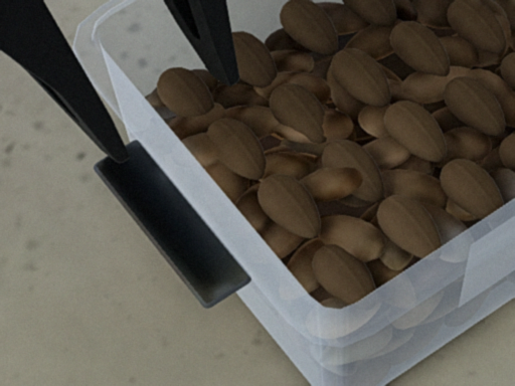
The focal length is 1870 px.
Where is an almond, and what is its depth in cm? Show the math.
Location: (464, 105)
Edges: (450, 80), (502, 133)
Size in pixels = √((502 − 450)² + (133 − 80)²) = 74 px
Physical size ≈ 2.3 cm
Distance = focal length × physical size ÷ size in pixels = 1870 × 2.3 ÷ 74 = 58.1 cm
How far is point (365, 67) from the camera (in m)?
0.562
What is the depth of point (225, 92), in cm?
57.1
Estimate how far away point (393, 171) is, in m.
0.548
